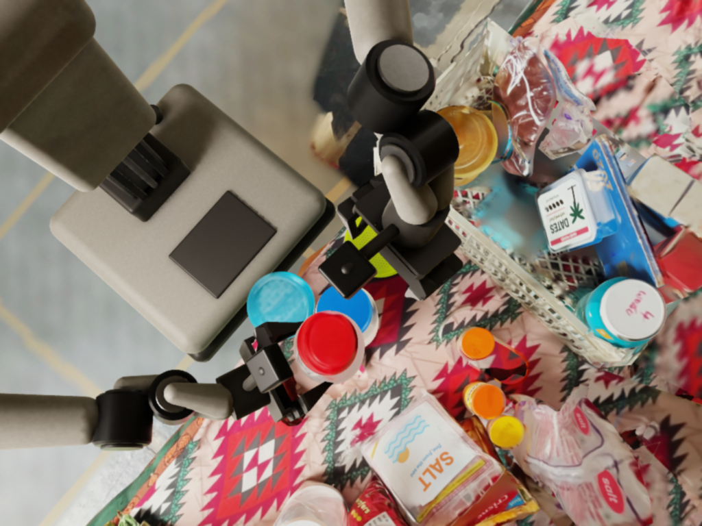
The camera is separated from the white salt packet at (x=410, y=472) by 39.4 inches.
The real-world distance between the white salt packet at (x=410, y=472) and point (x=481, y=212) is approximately 17.2 inches.
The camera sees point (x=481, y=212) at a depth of 44.7 inches.
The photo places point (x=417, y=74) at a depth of 22.2 inches.
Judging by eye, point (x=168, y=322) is 57.8 inches from the camera.
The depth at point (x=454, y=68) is 41.5 inches.
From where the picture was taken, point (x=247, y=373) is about 31.4 inches away.
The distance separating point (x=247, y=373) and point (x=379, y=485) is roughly 14.6 inches.
